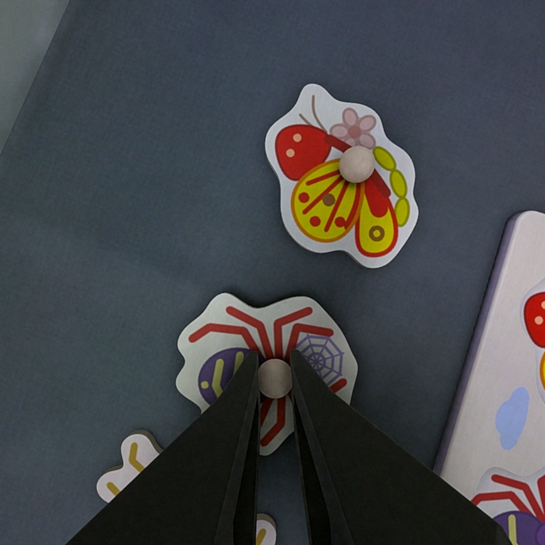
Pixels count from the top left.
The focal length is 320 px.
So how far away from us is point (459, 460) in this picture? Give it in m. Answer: 0.121 m
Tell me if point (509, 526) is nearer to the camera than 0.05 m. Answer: No
